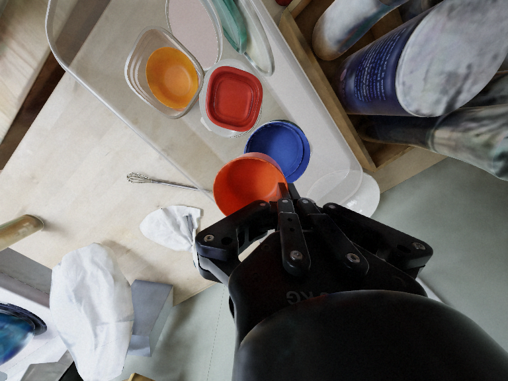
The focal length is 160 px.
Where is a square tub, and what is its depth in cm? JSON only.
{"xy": [153, 36], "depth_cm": 20.9}
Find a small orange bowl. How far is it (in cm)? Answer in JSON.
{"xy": [171, 76], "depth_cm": 24.9}
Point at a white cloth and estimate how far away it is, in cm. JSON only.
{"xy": [103, 298], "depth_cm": 37.4}
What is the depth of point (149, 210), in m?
0.377
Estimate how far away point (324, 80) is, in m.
0.223
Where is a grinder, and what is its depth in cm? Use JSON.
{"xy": [353, 22], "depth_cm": 16.5}
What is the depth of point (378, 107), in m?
0.183
